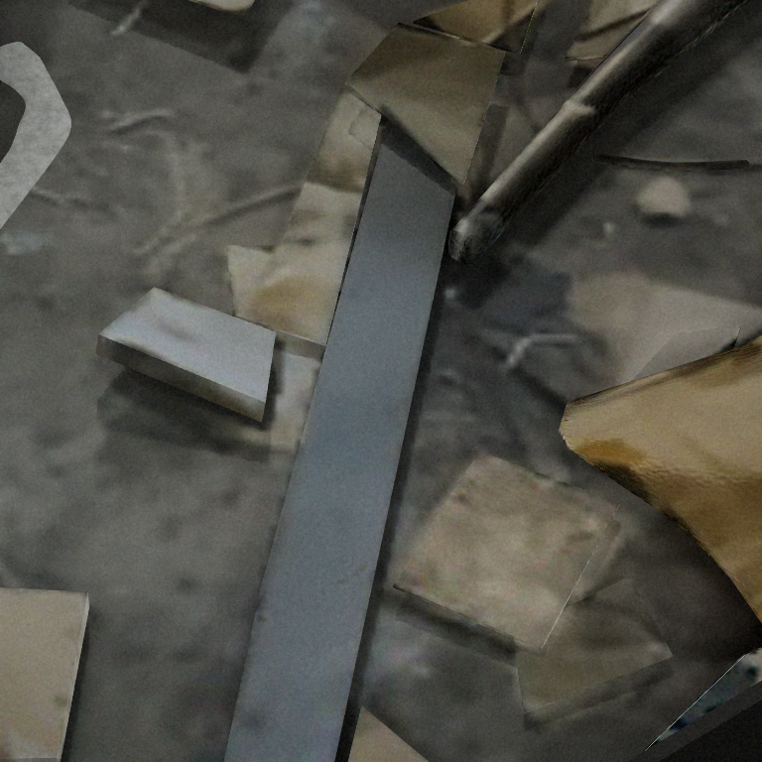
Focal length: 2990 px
what length is the small white slab at x=223, y=370
(A) 3.8 centimetres
(B) 6.9 centimetres
(C) 12.5 centimetres
-> (A) 3.8 centimetres
Could you figure out which of the flat blue-grey bar at x=304, y=662 and the white strip at x=18, y=165 is farther away?
(A) the flat blue-grey bar
(B) the white strip
-> (B) the white strip
How far into the scene is the small white slab at x=223, y=370, counting from the camera?
(A) 40.1 centimetres
(B) 67.8 centimetres
(C) 23.7 centimetres
(D) 14.0 centimetres
-> (B) 67.8 centimetres
